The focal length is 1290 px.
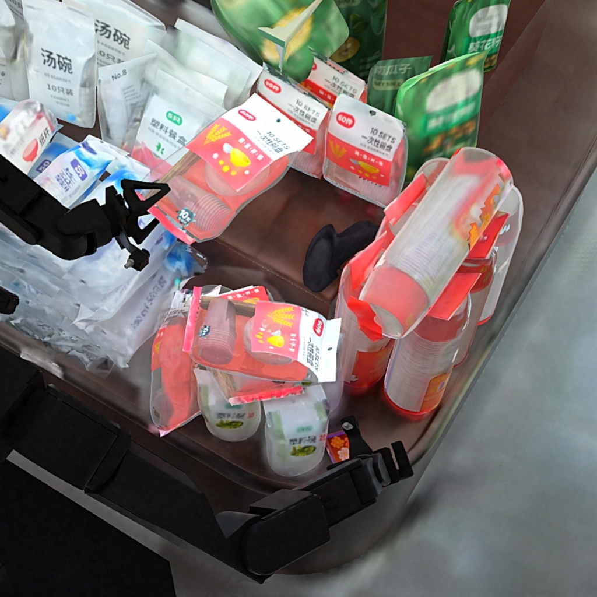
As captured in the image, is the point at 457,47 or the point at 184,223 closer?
the point at 184,223

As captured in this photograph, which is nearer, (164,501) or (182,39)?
(164,501)

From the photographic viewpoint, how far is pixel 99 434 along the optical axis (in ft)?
5.838

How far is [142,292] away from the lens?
241.8 centimetres

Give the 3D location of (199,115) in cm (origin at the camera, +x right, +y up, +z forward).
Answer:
(-18.2, 33.6, 236.3)

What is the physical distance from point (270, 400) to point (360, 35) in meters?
0.740

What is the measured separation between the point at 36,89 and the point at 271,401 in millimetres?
732

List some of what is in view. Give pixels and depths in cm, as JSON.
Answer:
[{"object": "white bowl pack", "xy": [68, 38], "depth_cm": 238.1}]

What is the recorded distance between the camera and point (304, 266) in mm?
2418

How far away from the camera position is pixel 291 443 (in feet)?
7.830

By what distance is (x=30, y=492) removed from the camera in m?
2.718

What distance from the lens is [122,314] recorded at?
2.389 m

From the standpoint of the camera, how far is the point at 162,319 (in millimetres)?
2423

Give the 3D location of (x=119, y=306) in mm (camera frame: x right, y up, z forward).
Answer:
(-327, -15, 2353)

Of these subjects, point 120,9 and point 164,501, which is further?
point 120,9

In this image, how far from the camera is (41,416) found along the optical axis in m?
1.774

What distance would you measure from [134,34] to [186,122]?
210 mm

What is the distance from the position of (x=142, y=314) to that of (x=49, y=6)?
0.592 meters
